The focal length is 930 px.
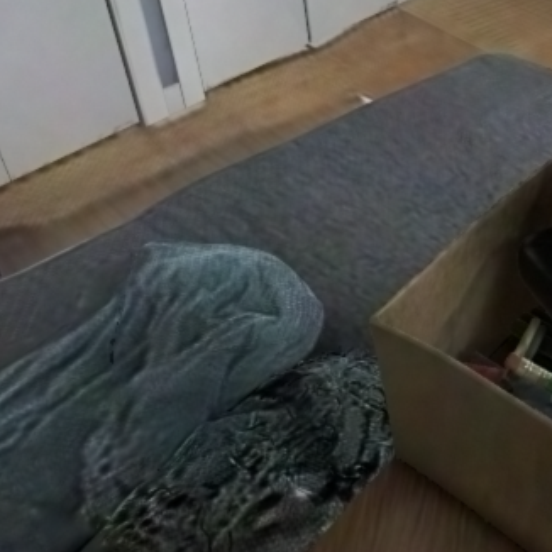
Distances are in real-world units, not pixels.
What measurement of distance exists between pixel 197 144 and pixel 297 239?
1.08 m

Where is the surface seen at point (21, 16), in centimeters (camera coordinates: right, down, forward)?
(-56.9, -58.6, 215.5)

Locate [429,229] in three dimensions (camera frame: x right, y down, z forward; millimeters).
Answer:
(225, -68, 1347)

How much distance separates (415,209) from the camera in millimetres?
1391

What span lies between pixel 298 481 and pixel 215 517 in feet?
0.30

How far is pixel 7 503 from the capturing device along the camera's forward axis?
1.02 meters

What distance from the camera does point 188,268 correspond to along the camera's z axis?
1.23 m

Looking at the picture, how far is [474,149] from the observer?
4.915 feet

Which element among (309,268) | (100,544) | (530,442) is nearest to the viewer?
(530,442)

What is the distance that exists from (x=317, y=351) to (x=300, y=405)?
0.509ft

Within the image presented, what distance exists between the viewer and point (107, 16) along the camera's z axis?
2.27m

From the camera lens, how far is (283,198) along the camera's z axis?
1461mm

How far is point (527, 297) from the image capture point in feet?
1.86

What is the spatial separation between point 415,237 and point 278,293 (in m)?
0.26

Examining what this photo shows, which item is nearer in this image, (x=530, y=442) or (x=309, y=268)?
(x=530, y=442)

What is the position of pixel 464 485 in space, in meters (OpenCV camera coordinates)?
(0.098, 0.108, 0.473)

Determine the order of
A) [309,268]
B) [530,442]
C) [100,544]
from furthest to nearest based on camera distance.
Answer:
[309,268], [100,544], [530,442]

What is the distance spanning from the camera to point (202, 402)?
1091 millimetres

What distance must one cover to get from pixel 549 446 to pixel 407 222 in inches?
39.03

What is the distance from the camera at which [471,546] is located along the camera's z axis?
0.47 meters

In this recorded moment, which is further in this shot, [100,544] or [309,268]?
[309,268]

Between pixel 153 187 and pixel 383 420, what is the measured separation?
1.38 metres
